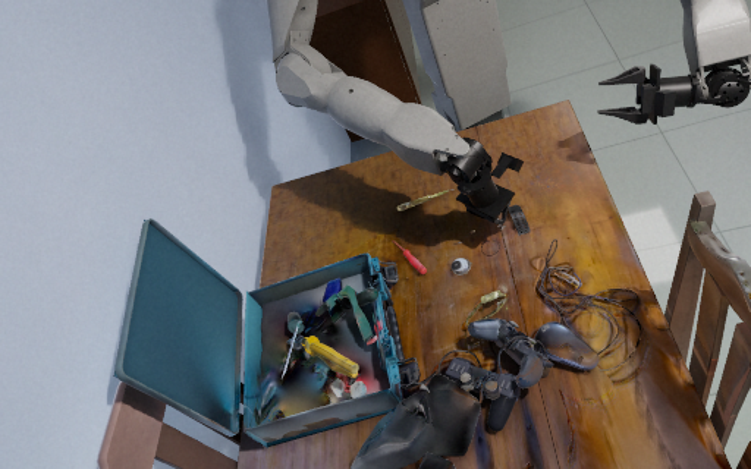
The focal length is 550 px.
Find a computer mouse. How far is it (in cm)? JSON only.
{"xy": [572, 346], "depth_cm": 94.2}
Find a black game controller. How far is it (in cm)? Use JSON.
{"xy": [506, 392], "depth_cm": 92.3}
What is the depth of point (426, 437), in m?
0.926
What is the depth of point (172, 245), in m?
1.055
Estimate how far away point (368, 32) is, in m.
2.435
